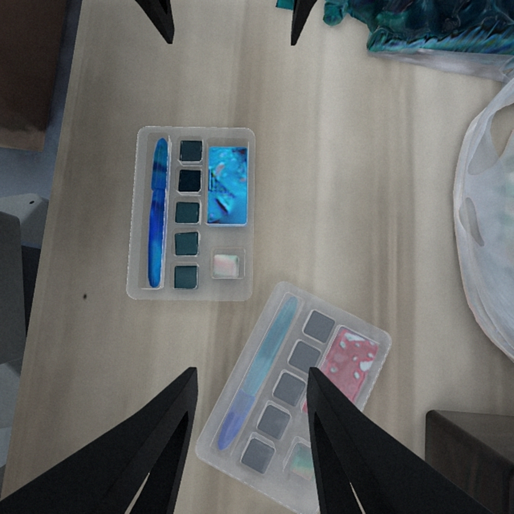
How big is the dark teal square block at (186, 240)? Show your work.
Physical size ~ 2.0 cm
Edge pixels: (186, 232), (186, 255)
Size in the image = 255 - 232 = 23 px
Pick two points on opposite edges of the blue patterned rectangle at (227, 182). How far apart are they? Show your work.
Physical size ~ 7.0 cm
Edge pixels: (227, 224), (228, 147)
Size in the image = sqrt((228 - 227)**2 + (224 - 147)**2) = 77 px
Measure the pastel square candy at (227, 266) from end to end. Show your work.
Physical size ~ 2.1 cm
Edge pixels: (213, 265), (238, 267)
Size in the image = sqrt((238 - 213)**2 + (267 - 265)**2) = 25 px
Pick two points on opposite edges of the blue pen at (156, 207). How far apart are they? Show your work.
Physical size ~ 12.9 cm
Edge pixels: (152, 287), (161, 138)
Size in the image = sqrt((161 - 152)**2 + (287 - 138)**2) = 149 px
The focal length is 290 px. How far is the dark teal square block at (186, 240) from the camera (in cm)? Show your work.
Distance from the camera = focal length * physical size / size in the image = 290 * 2.0 / 23 = 25.2 cm
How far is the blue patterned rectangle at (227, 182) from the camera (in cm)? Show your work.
Distance from the camera = focal length * physical size / size in the image = 290 * 7.0 / 77 = 26.4 cm
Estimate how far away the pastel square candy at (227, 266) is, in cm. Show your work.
Distance from the camera = focal length * physical size / size in the image = 290 * 2.1 / 25 = 24.4 cm
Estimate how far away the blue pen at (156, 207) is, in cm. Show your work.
Distance from the camera = focal length * physical size / size in the image = 290 * 12.9 / 149 = 25.1 cm
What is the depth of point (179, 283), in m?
0.237
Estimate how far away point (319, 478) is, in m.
0.085
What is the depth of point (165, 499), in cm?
8.0
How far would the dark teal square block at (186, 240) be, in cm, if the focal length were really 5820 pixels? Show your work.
Distance from the camera = focal length * physical size / size in the image = 5820 * 2.0 / 23 = 506.1 cm
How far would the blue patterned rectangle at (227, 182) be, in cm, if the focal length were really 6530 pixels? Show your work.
Distance from the camera = focal length * physical size / size in the image = 6530 * 7.0 / 77 = 593.6 cm
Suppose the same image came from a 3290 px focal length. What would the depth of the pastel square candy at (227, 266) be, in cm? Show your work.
Distance from the camera = focal length * physical size / size in the image = 3290 * 2.1 / 25 = 276.4 cm
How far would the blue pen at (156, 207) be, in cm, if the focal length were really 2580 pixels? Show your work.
Distance from the camera = focal length * physical size / size in the image = 2580 * 12.9 / 149 = 223.4 cm
